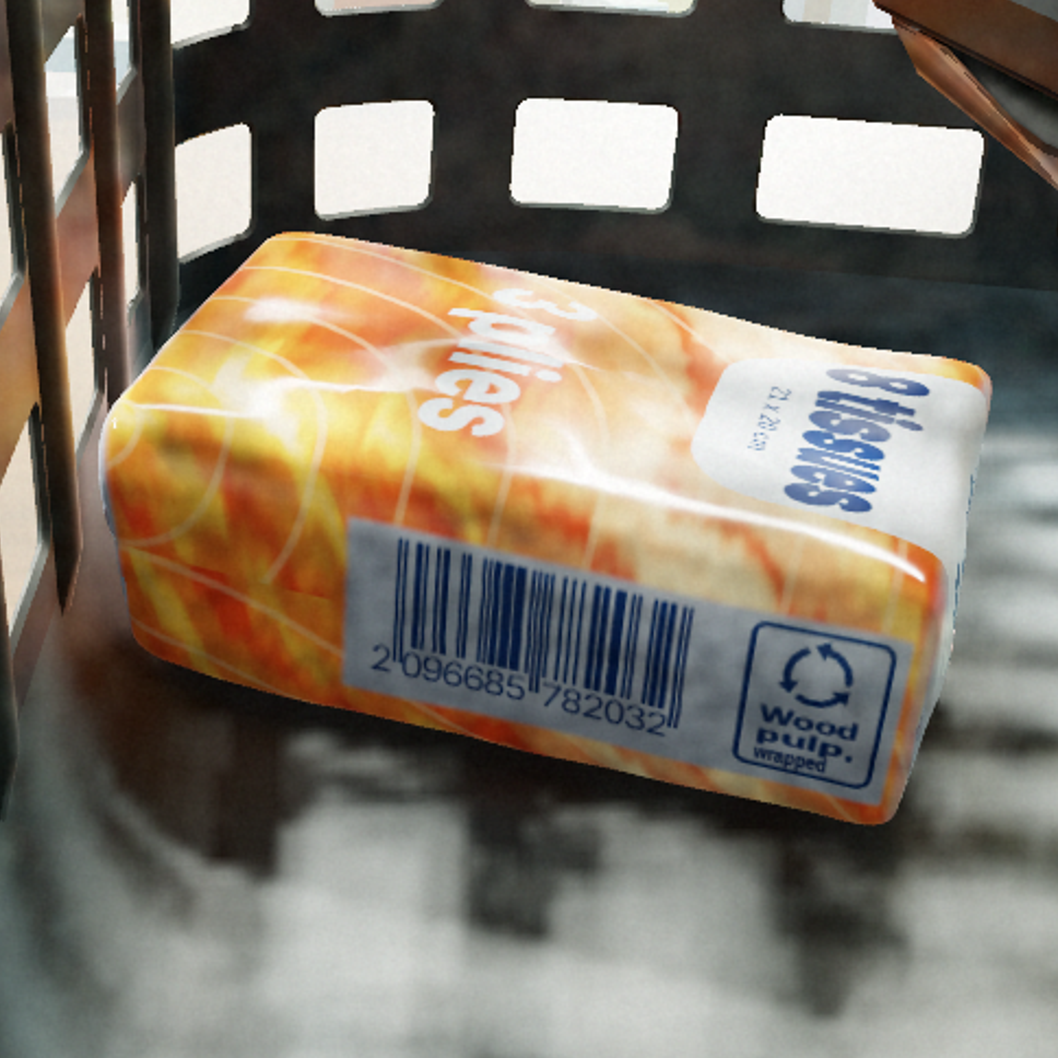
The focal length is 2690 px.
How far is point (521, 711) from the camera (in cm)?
22.7
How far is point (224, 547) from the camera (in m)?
0.228
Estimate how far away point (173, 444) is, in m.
0.227
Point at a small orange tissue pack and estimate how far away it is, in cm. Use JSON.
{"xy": [523, 604], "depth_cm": 22.1}
